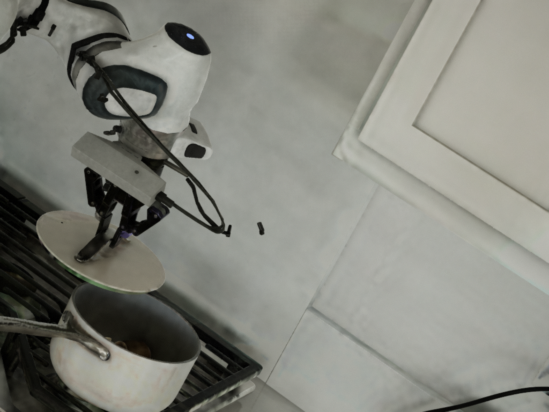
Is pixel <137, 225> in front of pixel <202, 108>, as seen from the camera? yep
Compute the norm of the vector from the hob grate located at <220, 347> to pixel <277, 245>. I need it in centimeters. 19
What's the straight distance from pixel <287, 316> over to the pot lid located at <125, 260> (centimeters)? 41
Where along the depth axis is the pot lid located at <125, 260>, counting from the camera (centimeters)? 233
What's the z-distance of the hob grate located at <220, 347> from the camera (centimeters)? 262
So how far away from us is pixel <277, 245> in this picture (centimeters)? 264
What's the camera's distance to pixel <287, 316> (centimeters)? 265
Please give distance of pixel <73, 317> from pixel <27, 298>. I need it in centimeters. 31
